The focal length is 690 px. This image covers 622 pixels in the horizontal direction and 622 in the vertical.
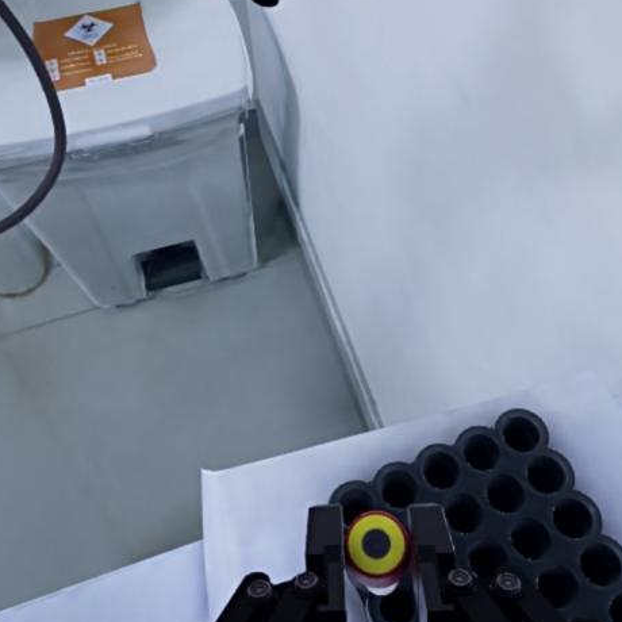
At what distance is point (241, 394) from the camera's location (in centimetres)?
117.3

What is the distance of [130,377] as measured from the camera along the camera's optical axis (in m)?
1.20

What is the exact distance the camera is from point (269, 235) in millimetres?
1337

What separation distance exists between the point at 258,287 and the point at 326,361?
0.20 metres

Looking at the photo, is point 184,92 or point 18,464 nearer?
point 184,92

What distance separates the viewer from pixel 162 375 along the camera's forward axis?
1199 mm

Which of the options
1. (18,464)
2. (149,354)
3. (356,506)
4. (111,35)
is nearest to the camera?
(356,506)

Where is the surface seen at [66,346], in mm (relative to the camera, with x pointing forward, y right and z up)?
(1237, -428, -62)

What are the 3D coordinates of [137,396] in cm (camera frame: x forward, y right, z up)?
(118.1, -29.1, -14.3)

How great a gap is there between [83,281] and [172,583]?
3.129ft

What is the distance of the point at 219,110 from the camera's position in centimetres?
85.8

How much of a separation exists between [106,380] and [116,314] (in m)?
0.13

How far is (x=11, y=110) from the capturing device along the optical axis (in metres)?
0.85

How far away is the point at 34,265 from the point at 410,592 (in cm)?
116.3

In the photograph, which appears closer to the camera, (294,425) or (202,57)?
(202,57)

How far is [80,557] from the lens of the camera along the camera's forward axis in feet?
3.46

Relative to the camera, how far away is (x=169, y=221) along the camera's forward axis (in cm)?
106.7
